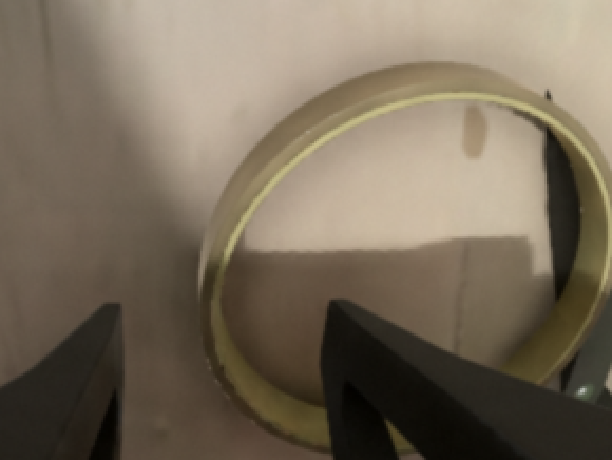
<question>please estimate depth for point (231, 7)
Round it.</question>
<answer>Around 10 cm.</answer>
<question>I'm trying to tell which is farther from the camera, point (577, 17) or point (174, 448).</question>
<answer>Point (174, 448).</answer>
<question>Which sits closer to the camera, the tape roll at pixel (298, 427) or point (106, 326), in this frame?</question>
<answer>Point (106, 326).</answer>
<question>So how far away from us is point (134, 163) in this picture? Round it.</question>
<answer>Around 11 cm.</answer>
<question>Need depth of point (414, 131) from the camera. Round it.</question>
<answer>Around 12 cm.</answer>
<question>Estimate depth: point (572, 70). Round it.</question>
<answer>Around 12 cm.</answer>
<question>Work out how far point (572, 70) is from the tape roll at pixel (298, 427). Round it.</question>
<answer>Around 9 cm.</answer>
